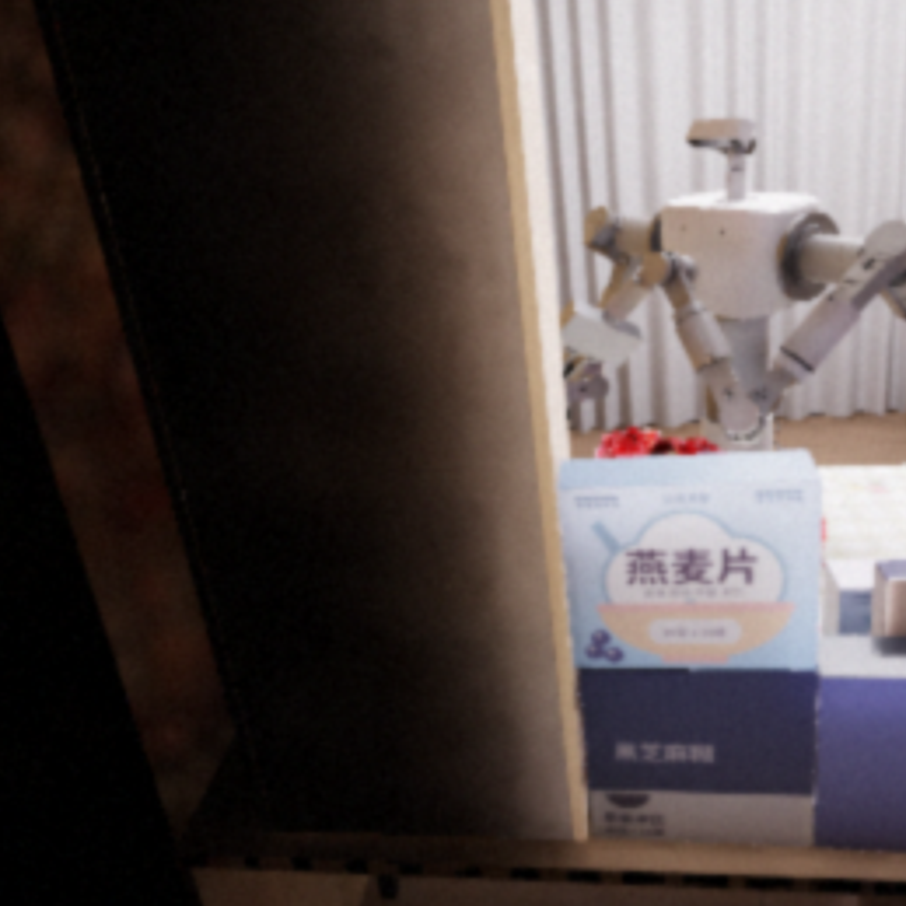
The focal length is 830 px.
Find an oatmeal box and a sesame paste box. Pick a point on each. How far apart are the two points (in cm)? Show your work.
Oatmeal box: pixel (683, 529), depth ≈ 87.9 cm
Sesame paste box: pixel (746, 736), depth ≈ 96.1 cm
Offset across the image ≈ 26.9 cm
Depth offset = 96.1 - 87.9 = 8.2 cm
Total distance = √(offset across the image² + depth offset²) = √(26.9² + 8.2²) = 28.1 cm
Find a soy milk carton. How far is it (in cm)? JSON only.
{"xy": [893, 739], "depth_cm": 92.7}
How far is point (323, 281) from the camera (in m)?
0.831
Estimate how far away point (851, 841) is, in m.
0.990
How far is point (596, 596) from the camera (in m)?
0.928
